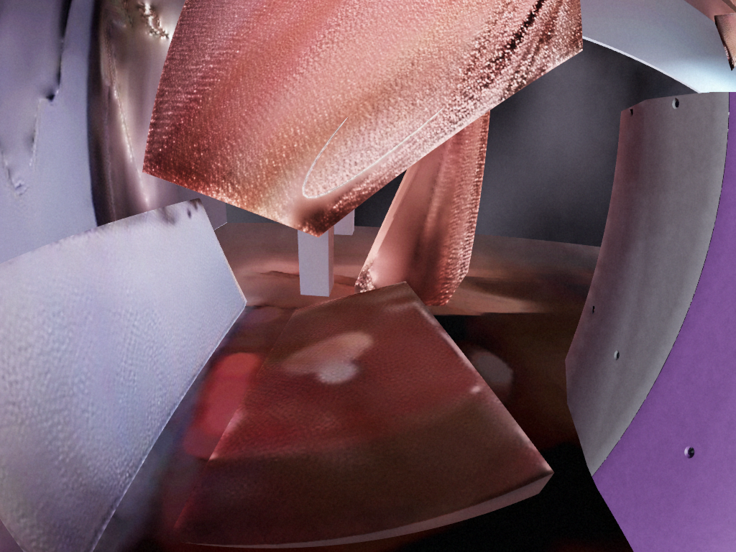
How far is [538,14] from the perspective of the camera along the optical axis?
0.297m

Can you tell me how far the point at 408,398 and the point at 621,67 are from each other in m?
1.182

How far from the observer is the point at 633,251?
17.1 cm

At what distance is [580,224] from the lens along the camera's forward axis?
91.4 centimetres

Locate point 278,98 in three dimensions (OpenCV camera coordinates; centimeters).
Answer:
(-11.8, -23.4, 38.1)

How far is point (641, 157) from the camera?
15.7cm

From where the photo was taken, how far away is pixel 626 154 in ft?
0.621

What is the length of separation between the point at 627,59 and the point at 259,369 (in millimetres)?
1312

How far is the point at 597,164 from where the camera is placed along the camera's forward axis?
2.727 ft

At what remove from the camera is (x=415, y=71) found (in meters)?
0.350

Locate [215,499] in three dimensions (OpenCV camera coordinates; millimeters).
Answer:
(-120, 176, 198)

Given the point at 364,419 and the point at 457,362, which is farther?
the point at 457,362

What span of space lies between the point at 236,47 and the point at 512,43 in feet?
1.221

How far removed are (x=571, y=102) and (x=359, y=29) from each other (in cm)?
78.6

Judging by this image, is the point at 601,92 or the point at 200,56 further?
the point at 601,92

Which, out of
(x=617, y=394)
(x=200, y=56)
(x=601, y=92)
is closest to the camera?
(x=617, y=394)

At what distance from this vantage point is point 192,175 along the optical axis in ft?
1.417
